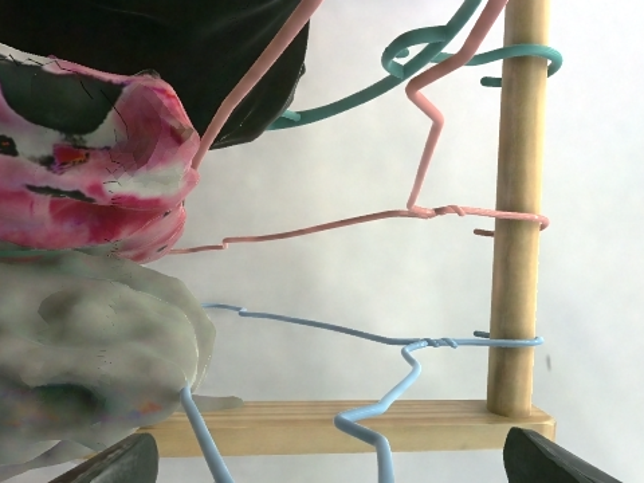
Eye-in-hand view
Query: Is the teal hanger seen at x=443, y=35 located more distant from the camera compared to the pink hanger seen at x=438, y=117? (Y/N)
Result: Y
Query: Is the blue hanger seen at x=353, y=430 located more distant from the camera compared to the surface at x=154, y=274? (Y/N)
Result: N
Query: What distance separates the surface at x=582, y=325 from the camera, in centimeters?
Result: 58.7 centimeters
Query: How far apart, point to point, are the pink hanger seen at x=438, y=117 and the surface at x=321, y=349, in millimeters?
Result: 368 millimeters
